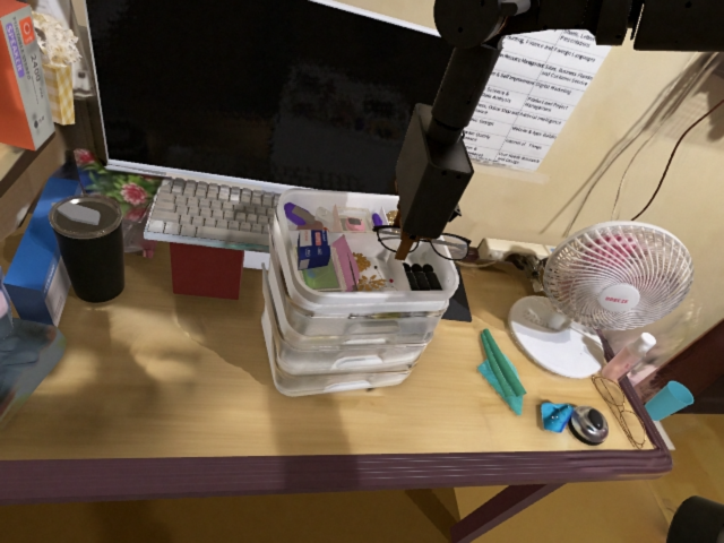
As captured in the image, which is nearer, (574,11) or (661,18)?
(661,18)

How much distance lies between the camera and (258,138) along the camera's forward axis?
0.68 metres

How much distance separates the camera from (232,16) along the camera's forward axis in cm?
54.1

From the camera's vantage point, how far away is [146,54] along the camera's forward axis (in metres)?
0.57

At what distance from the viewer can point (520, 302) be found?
978 mm

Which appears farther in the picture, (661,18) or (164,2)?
(164,2)

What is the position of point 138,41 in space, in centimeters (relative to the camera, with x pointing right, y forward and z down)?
(-28.4, 55.2, -29.3)

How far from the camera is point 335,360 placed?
0.66m

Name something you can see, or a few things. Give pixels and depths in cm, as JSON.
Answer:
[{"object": "red box", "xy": [195, 259], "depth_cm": 72.4}, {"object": "white keyboard", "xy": [189, 204], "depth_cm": 72.2}, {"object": "white desk fan", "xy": [611, 251], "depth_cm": 74.4}, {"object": "black tumbler", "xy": [88, 273], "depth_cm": 66.6}]

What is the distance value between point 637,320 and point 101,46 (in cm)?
92.6

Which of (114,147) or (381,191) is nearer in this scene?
(114,147)

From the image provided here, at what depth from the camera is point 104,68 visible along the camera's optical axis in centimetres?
57.4

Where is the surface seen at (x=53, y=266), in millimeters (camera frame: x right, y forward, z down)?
(-463, 652, -8)

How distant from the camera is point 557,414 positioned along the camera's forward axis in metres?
0.77

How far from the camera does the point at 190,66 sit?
0.58 metres

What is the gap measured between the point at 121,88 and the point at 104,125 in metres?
0.07

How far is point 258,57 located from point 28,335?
0.51m

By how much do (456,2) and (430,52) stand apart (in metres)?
0.30
